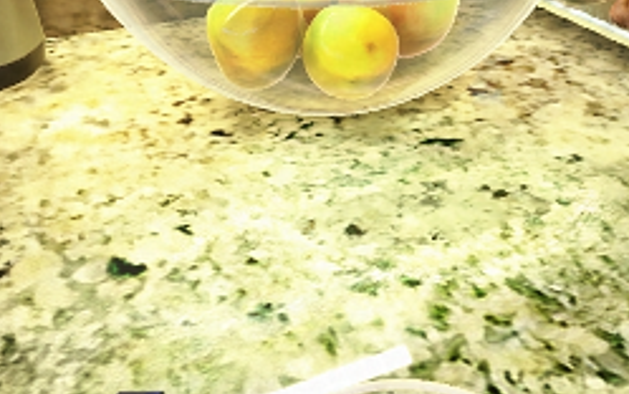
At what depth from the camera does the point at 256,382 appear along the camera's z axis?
0.23 meters

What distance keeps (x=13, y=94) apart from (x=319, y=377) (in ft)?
1.03

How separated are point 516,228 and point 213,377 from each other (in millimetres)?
156

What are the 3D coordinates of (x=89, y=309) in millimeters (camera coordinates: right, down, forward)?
(-91, 46, 271)

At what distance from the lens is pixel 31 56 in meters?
0.46

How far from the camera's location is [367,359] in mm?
240

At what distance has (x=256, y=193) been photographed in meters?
0.33

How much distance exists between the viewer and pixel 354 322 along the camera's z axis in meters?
0.26

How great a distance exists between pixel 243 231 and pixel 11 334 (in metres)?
0.10

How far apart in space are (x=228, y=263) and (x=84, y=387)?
0.255ft

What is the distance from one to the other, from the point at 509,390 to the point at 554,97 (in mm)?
247

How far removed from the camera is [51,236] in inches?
12.27

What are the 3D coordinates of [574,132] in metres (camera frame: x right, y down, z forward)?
(0.158, -0.039, 0.371)

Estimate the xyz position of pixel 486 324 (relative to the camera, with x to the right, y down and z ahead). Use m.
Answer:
(0.070, 0.051, 0.251)

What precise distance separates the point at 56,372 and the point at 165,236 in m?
0.08

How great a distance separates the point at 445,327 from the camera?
25.1cm

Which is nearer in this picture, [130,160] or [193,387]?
[193,387]

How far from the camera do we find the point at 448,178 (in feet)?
1.11

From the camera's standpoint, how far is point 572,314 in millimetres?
253
